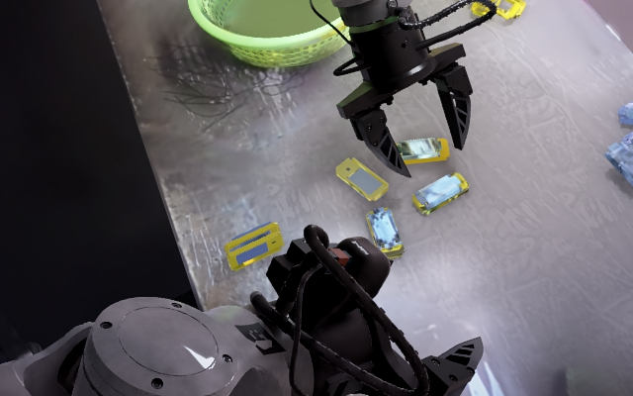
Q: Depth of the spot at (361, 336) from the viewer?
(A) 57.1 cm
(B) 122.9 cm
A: A
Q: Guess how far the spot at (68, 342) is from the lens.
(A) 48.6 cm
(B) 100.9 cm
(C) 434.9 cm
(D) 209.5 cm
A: A
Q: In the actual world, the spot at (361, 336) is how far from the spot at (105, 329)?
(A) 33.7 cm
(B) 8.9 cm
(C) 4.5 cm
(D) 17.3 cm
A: D
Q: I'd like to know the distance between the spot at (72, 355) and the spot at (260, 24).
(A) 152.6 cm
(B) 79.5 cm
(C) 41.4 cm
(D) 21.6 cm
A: B
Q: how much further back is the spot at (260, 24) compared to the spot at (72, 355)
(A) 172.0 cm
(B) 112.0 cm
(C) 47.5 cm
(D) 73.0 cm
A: D
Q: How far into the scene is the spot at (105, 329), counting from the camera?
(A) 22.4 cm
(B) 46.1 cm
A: B
